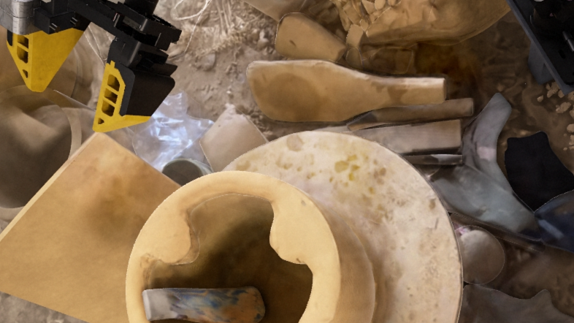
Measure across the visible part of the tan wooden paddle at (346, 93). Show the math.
Real size ≈ 9.8 cm
Opposite edges: (346, 65), (346, 119)
Size in the image = 119 - 65 = 54 px
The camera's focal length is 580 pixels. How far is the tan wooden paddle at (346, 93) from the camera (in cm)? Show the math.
Distance from the camera = focal length · real size / size in the image = 580 · 9.8 / 54 = 105.3 cm
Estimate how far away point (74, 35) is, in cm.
46.8
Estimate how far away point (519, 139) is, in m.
0.971
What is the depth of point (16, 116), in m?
1.114
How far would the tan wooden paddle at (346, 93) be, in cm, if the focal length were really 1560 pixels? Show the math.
Distance from the camera = focal length · real size / size in the image = 1560 · 9.8 / 54 = 283.1 cm
